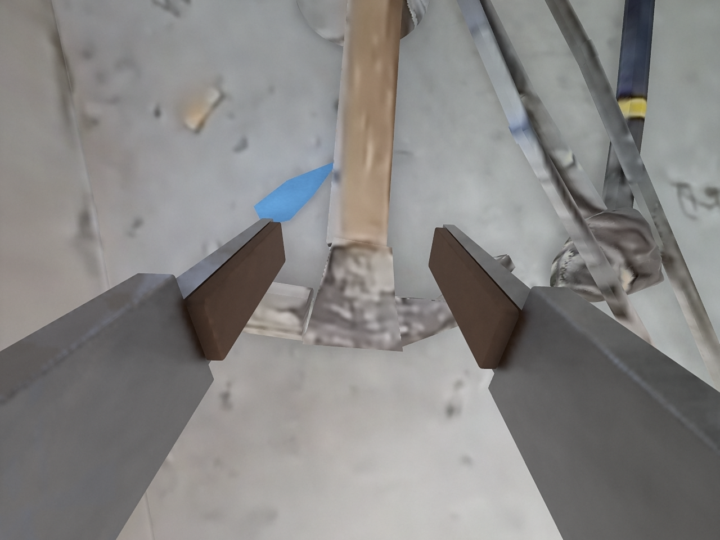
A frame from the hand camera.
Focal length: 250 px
Based on this photo, what's the distance between the small blue plastic scrap @ column 275, row 208 and the spot at column 364, row 245 (centimeters)? 6 cm
Verify: the small blue plastic scrap @ column 275, row 208 has smaller depth from the camera than the spot at column 398, row 322. no
i need the depth for the long narrow strips @ column 499, row 76
(in centimeters) 10 cm
So how far away from us is the spot at column 364, row 245 in this picture (centimeters)? 10 cm
From the camera, how far is the spot at column 121, row 491 (centimeters)? 3 cm
How far is the spot at column 389, row 269 from where the picture was taken (centimeters)? 10 cm
How far does the spot at column 639, row 17 lie from the point of view of this shot (centimeters)? 13 cm
which of the spot at column 435, row 277 and the spot at column 639, row 381 does the camera see from farther away the spot at column 435, row 277
